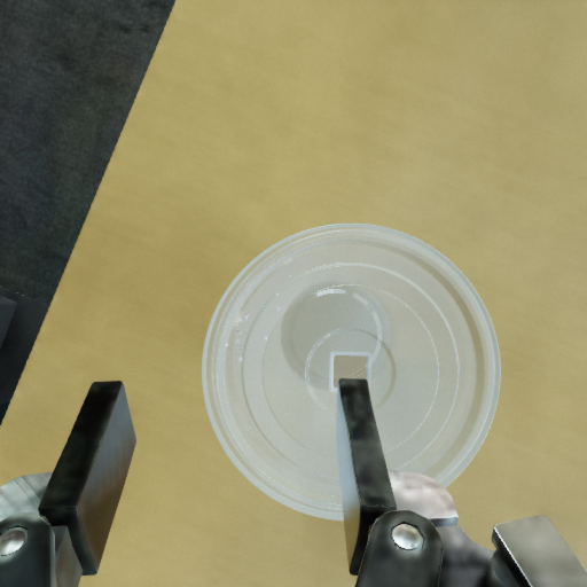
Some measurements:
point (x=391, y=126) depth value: 298 millimeters
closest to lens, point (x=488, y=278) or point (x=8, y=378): point (x=488, y=278)
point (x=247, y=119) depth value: 300 millimeters
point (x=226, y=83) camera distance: 299 millimeters
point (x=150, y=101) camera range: 301 millimeters
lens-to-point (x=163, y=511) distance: 307 millimeters
